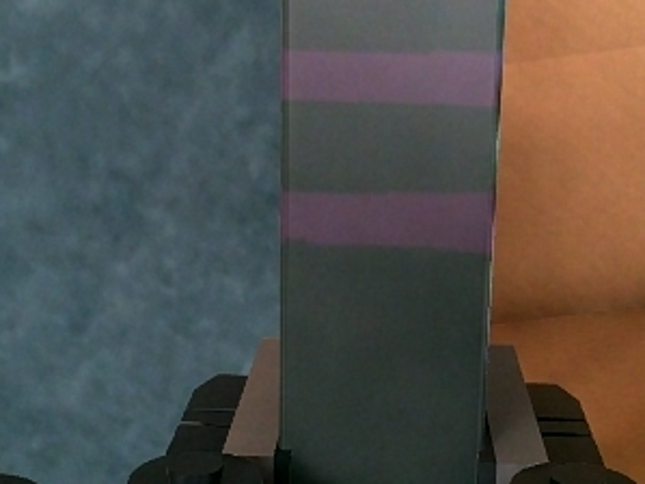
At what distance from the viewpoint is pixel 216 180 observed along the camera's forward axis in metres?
0.406

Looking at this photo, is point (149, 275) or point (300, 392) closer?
point (300, 392)

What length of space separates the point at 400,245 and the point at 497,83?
1.7 cm

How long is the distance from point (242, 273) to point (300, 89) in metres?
0.300

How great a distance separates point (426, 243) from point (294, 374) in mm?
18

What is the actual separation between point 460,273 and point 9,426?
1.101ft

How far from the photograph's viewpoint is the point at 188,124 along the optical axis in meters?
0.402

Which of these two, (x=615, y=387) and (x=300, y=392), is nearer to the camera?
(x=300, y=392)

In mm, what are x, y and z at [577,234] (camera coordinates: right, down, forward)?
(80, -2, 402)

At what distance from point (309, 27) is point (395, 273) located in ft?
0.079

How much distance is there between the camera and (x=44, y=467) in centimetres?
43.3

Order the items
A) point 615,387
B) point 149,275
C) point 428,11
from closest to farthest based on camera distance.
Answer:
point 428,11
point 615,387
point 149,275

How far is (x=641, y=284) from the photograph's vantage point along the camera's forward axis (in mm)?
405

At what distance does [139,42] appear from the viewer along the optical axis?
396mm

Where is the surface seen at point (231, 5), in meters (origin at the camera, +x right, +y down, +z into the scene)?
(-0.027, -0.072, 0.392)

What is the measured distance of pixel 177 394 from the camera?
1.393ft

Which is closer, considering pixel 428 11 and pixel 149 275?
pixel 428 11

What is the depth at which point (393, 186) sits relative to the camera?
118mm

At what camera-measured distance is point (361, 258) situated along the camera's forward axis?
12.0 centimetres

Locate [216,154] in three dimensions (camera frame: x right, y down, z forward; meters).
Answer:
(-0.033, -0.027, 0.404)

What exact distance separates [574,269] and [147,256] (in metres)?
0.135

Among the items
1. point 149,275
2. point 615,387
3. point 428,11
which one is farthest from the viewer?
point 149,275

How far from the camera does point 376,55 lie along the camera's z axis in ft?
0.376
